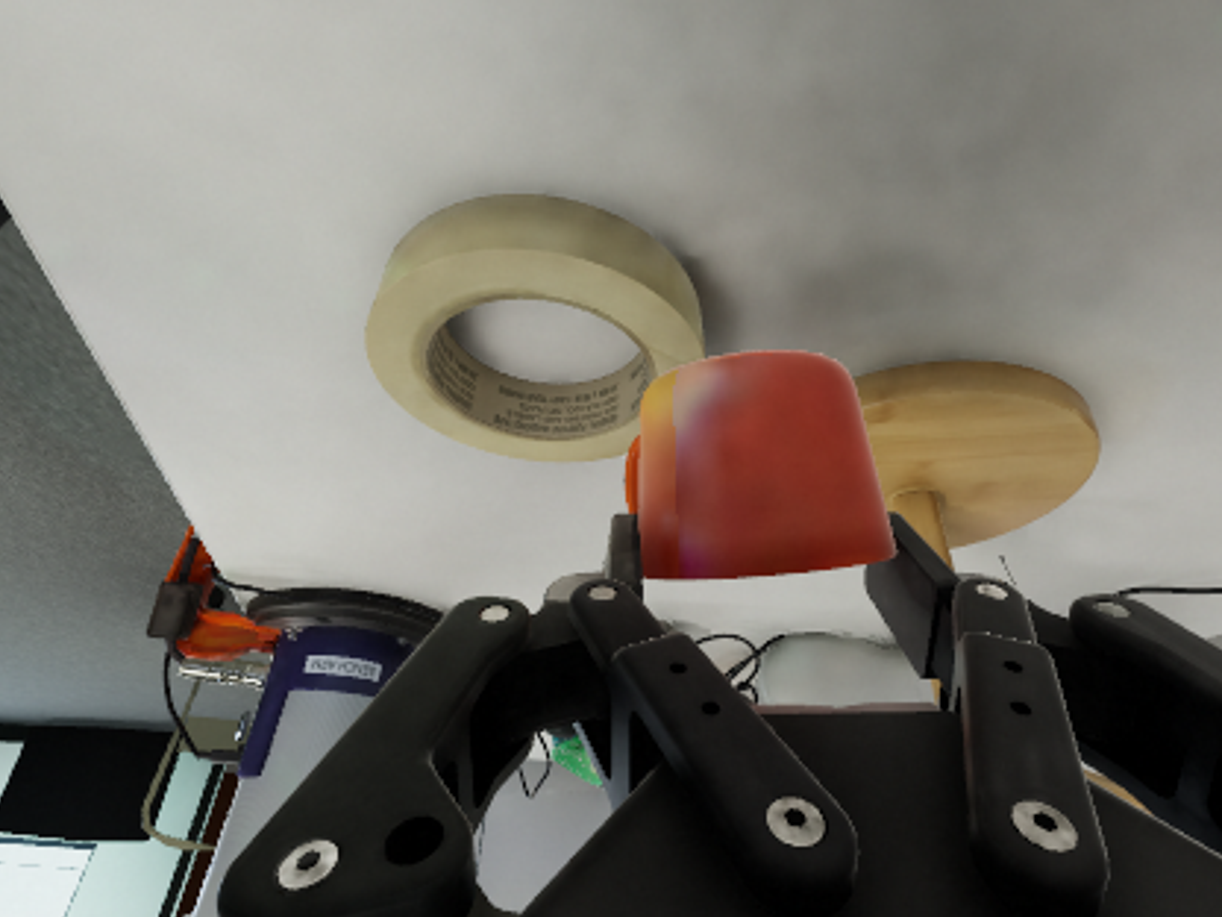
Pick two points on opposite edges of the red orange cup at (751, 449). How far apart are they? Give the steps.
Real size ≈ 4.4 cm
Edges: (739, 352), (767, 575)
Size in pixels = sqrt((767 - 739)^2 + (575 - 352)^2) = 225 px
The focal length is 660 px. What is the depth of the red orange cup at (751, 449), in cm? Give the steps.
Depth = focal length * real size / size in pixels = 660 * 4.4 / 225 = 12.9 cm
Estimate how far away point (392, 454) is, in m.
0.32
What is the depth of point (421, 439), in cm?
31.2
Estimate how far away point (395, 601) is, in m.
0.48
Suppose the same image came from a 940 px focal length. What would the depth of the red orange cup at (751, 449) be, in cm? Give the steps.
Depth = focal length * real size / size in pixels = 940 * 4.4 / 225 = 18.4 cm
